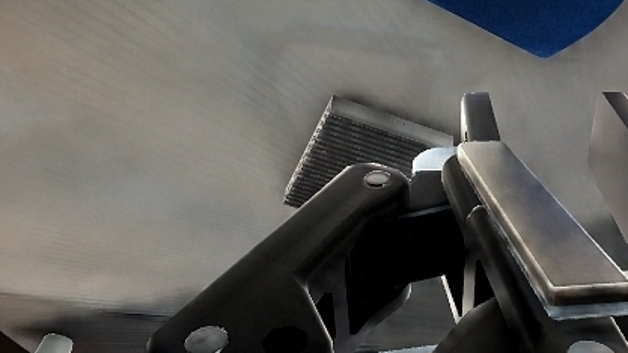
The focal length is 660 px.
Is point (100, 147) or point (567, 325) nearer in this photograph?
point (567, 325)

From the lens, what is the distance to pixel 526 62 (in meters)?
0.266

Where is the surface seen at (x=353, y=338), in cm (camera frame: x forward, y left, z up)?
(11.7, -0.7, -2.9)

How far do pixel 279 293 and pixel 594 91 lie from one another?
8.85 inches

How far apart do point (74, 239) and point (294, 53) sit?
0.227 metres

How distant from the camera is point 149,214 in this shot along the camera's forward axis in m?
0.402

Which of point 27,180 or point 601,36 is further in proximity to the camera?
point 27,180

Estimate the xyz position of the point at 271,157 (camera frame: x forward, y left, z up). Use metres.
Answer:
(0.342, 0.021, 0.010)

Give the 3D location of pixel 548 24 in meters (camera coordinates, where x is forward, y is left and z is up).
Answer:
(0.229, -0.085, 0.055)

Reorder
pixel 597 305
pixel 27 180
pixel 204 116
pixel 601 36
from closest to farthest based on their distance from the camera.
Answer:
pixel 597 305, pixel 601 36, pixel 204 116, pixel 27 180

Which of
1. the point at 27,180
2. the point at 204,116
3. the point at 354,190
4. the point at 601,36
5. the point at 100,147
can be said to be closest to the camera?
the point at 354,190

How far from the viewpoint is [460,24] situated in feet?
0.841

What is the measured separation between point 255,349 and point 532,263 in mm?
36

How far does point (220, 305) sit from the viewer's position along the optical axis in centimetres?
9.2

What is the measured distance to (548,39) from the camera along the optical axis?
234mm

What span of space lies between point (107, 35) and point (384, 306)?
0.213 metres

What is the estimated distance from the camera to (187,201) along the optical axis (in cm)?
38.5

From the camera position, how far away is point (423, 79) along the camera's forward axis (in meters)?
0.283

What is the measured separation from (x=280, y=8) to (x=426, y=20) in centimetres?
5.8

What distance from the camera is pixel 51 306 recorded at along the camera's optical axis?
0.524 metres

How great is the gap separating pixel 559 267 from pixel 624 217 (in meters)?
0.075

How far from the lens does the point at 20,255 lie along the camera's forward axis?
46.4 cm

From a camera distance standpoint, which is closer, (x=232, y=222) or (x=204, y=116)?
(x=204, y=116)
